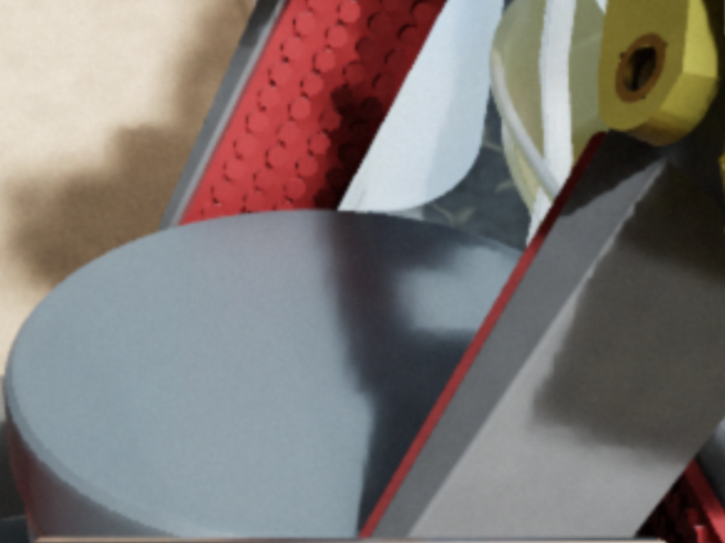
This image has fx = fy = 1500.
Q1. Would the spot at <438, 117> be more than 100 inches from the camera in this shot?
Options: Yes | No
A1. No

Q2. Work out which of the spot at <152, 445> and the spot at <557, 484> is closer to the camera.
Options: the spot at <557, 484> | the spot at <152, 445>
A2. the spot at <557, 484>

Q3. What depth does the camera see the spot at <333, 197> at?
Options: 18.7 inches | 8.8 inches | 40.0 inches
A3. 8.8 inches

